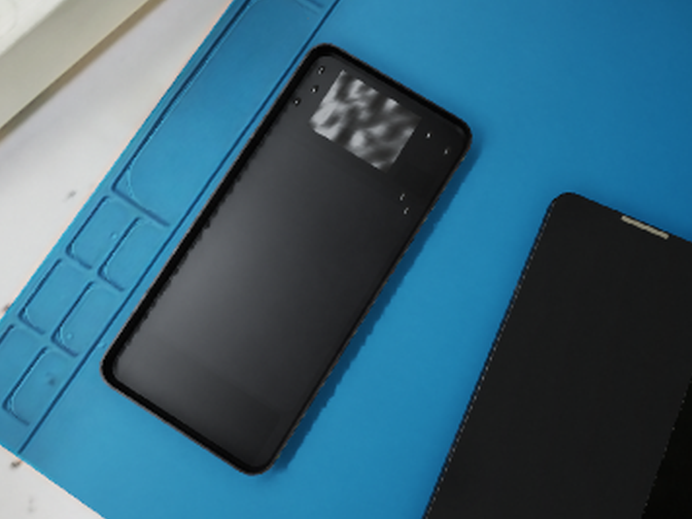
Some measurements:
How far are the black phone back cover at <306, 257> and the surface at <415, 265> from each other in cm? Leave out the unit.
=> 4.1
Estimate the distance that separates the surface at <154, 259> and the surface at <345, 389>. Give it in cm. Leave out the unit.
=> 8.6
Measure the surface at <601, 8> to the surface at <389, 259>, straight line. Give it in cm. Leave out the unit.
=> 13.2
